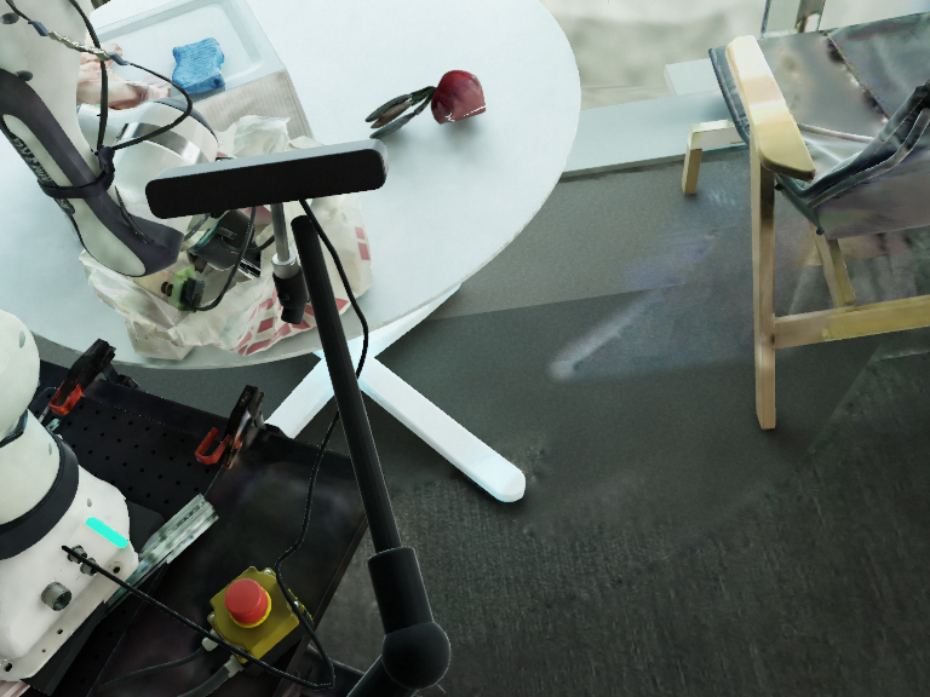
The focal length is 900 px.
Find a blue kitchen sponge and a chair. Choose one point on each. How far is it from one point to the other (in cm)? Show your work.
Blue kitchen sponge: at (196, 58), depth ~ 124.8 cm
Chair: at (890, 133), depth ~ 123.4 cm
Gap in the image plane ~ 96.2 cm
Depth gap = 124.8 - 123.4 = 1.4 cm
Distance = sqrt(gap in the image plane**2 + depth gap**2) = sqrt(96.2**2 + 1.4**2) = 96.2 cm
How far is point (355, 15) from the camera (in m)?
1.56
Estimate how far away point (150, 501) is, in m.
1.01
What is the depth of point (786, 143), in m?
1.49
